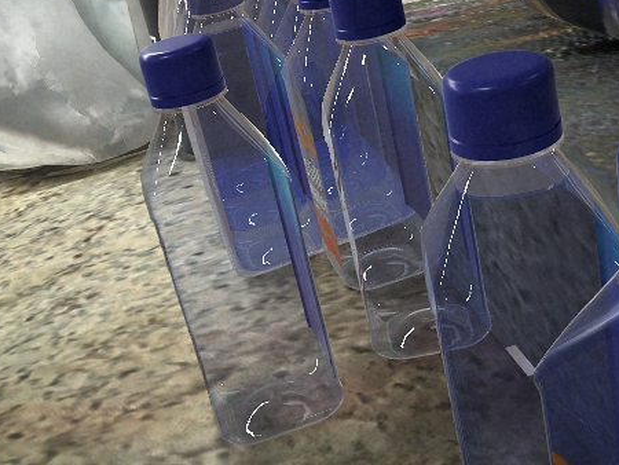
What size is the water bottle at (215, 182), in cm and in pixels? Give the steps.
Real size ≈ 17.9 cm
Edges: (169, 38), (295, 430)
Size in pixels = √((295 − 169)² + (430 − 38)²) = 412 px
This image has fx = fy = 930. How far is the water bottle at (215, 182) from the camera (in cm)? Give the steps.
Distance from the camera = focal length × real size ÷ size in pixels = 930 × 17.9 ÷ 412 = 40.4 cm
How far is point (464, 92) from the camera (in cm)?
25.0
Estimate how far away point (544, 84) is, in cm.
24.8
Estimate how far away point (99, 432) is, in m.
0.460
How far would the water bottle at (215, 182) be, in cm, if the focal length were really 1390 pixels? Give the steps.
Distance from the camera = focal length × real size ÷ size in pixels = 1390 × 17.9 ÷ 412 = 60.4 cm
